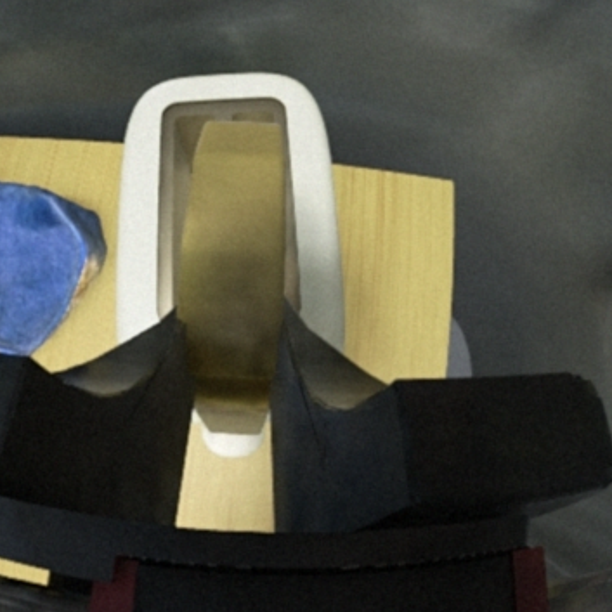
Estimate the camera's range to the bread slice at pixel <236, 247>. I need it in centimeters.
11.2
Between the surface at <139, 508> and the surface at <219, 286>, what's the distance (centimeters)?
5.4
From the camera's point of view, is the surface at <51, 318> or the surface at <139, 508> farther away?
surface at <51, 318>
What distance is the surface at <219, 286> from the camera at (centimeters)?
11.0
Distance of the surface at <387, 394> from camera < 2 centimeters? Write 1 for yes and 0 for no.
0
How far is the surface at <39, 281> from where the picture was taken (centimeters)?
40.8
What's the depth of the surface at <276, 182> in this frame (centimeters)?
12.1
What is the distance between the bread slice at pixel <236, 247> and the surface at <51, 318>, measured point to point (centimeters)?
37.7
